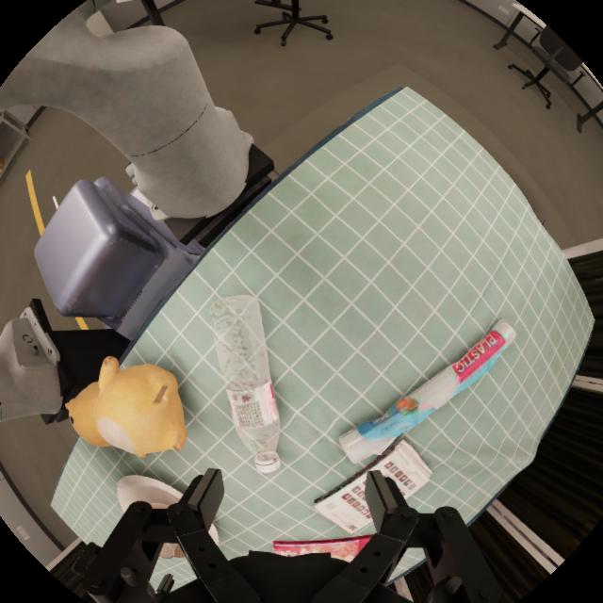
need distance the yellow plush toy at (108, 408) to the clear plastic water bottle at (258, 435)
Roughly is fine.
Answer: approx 18 cm
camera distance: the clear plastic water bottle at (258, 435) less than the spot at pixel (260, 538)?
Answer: yes
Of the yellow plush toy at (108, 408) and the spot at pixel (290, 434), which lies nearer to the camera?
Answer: The yellow plush toy at (108, 408) is nearer.
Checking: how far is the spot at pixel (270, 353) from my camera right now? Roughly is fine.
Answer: Estimated at 32 cm.
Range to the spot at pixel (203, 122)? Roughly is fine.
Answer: About 19 cm from the camera.
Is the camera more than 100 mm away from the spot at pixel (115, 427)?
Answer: yes
